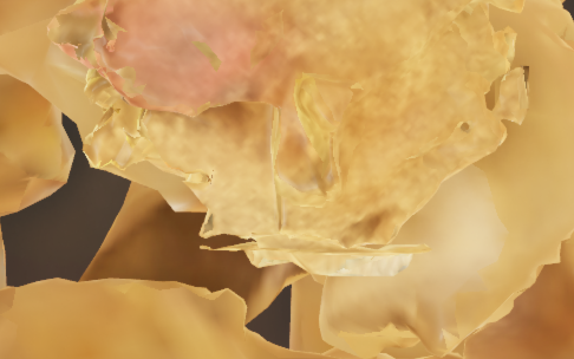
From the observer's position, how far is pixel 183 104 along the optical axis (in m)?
0.182

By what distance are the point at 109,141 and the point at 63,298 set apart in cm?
5.3

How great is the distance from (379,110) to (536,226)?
0.040 meters

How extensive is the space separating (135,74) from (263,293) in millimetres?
98

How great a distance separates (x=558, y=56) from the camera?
0.723ft

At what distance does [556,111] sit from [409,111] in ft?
0.114

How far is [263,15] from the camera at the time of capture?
0.181 m

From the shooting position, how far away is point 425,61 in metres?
0.192

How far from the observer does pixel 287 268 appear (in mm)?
271

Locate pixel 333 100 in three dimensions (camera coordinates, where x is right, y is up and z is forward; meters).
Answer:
(0.007, 0.011, 0.183)

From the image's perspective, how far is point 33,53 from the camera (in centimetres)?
22.5

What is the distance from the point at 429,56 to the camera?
0.631ft

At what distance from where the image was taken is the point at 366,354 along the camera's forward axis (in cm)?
24.6

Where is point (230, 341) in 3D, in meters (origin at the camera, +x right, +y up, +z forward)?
(-0.011, -0.031, 0.251)

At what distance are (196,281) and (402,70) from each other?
0.305ft

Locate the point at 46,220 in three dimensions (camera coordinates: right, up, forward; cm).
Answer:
(-6.1, -1.0, 33.5)

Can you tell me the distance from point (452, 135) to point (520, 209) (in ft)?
0.074

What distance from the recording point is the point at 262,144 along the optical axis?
0.194 metres
